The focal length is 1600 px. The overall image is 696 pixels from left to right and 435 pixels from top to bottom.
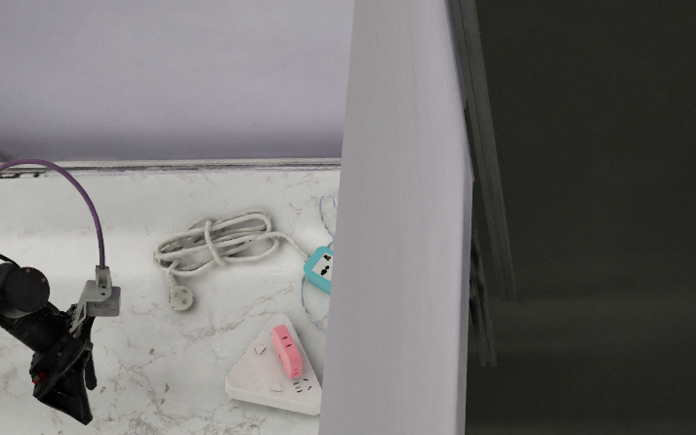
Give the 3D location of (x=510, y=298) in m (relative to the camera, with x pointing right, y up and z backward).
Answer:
(0.309, -0.155, -3.050)

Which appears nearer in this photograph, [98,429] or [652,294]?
[98,429]

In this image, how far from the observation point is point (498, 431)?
293.8 cm

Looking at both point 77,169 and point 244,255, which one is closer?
point 244,255

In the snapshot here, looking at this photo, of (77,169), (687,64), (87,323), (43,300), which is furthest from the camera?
(687,64)

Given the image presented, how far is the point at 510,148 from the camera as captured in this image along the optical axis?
322.5 cm

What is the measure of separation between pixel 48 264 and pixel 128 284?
13.1 cm

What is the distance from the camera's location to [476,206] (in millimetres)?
3173

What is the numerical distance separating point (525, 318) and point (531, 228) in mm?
194

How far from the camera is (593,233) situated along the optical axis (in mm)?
3104

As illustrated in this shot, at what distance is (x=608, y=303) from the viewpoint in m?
3.028

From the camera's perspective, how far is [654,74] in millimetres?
3257

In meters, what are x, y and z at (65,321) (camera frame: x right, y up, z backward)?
(-0.365, -0.135, -2.072)

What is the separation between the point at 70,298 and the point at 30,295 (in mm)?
351

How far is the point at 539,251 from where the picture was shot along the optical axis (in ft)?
10.183

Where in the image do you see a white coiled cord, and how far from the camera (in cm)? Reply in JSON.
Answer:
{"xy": [180, 294], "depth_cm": 227.6}

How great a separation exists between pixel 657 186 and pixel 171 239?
3.931ft

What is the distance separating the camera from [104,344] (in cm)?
228.1

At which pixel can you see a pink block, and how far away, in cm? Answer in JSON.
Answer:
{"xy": [293, 370], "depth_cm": 213.7}
